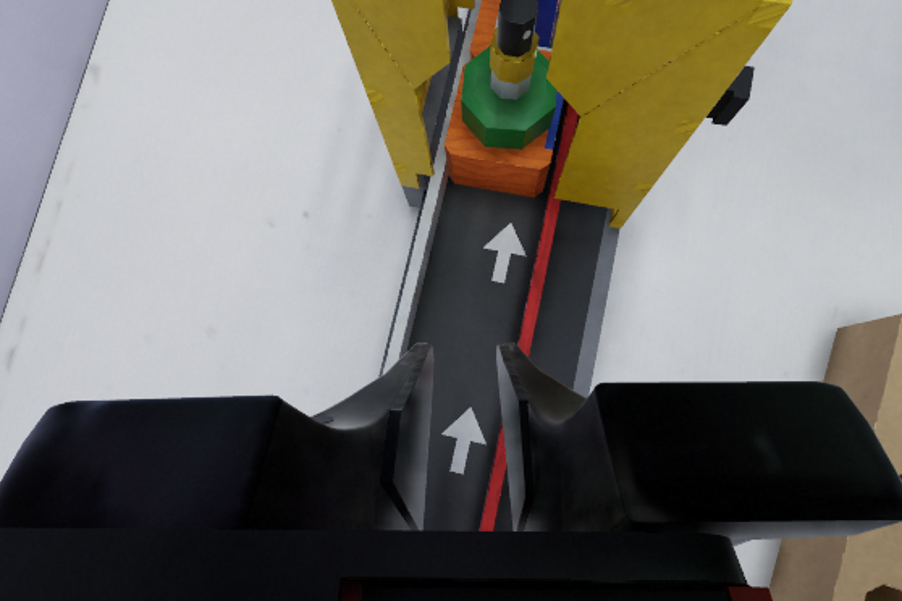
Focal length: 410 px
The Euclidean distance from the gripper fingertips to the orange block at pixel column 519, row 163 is 14.1 cm.
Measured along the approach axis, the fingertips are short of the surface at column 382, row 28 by 9.8 cm.
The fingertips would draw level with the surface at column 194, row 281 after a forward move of 12.9 cm.
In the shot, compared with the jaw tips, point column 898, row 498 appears lower.
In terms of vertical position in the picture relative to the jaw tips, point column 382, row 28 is further up.
